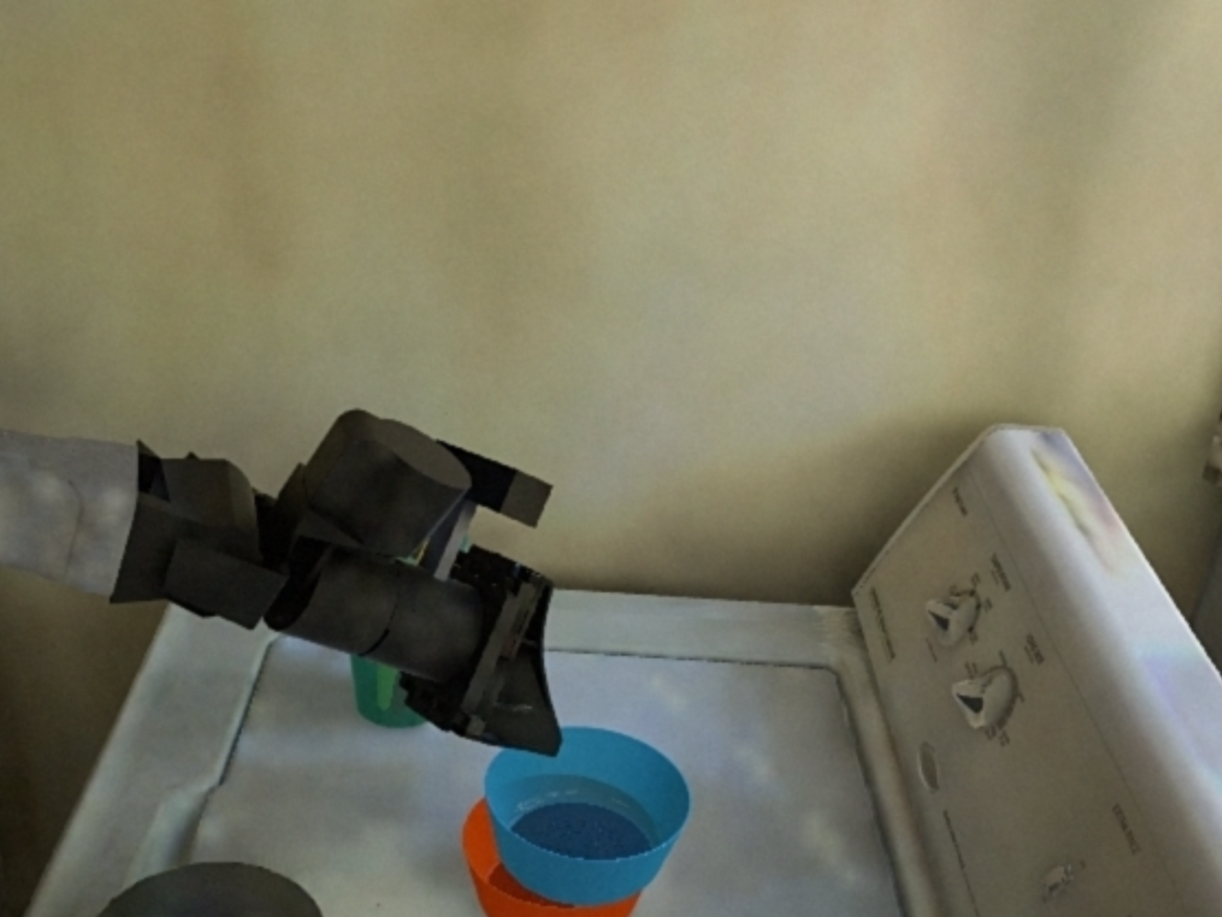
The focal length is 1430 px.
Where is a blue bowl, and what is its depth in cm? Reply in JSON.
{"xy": [573, 854], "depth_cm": 84.2}
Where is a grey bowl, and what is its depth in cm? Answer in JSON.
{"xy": [148, 907], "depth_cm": 78.0}
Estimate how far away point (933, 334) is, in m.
1.145
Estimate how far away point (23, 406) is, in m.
1.138
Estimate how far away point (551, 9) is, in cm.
100.3
